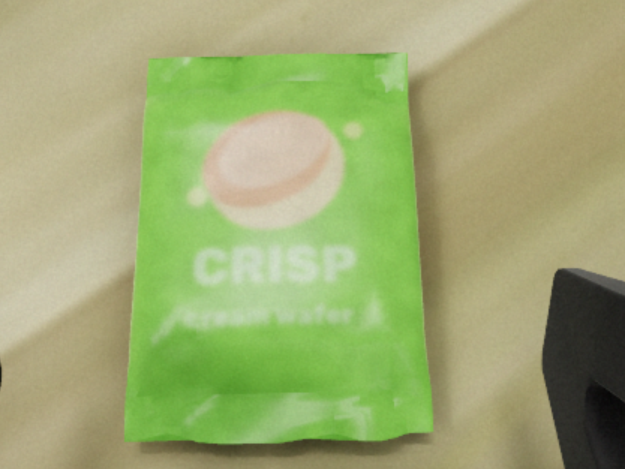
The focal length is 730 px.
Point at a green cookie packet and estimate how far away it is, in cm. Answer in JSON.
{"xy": [291, 222], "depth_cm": 12.4}
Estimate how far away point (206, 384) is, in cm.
12.2
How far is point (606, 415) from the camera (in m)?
0.076
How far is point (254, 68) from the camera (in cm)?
14.3
